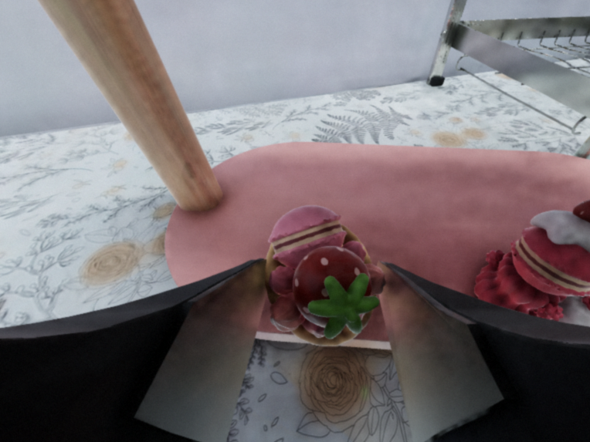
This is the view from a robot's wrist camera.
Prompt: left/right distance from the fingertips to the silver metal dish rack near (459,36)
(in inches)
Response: About 7.8 inches to the right, I think.

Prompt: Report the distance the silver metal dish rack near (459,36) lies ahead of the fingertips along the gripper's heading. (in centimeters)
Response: About 37.6 centimeters, forward only.

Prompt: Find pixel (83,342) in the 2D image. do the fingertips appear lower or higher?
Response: In the 2D image, the fingertips appear higher than pixel (83,342).

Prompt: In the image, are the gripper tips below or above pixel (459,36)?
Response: The gripper tips appear below pixel (459,36) in the image.

